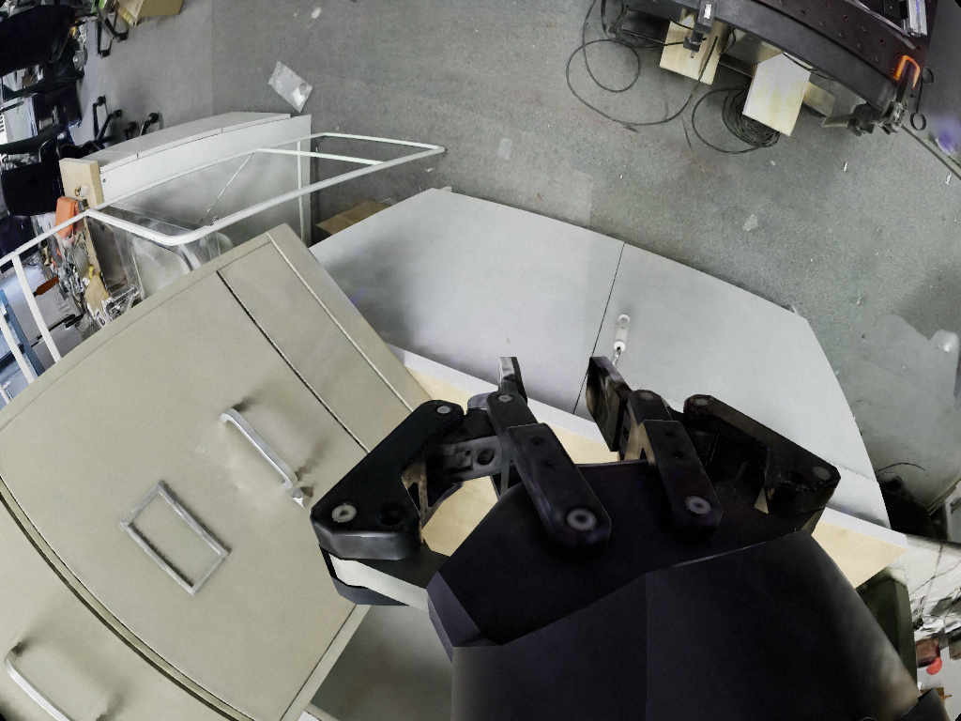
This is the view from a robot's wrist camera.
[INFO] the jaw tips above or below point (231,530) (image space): above
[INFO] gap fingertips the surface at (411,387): 14.2 inches
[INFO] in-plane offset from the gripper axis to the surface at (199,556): left by 10.6 inches, down by 7.2 inches
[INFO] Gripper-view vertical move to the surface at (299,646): down
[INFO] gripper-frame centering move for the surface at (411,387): left by 4.2 inches, down by 6.1 inches
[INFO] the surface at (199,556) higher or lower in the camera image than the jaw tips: lower
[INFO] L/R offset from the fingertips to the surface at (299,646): left by 7.7 inches
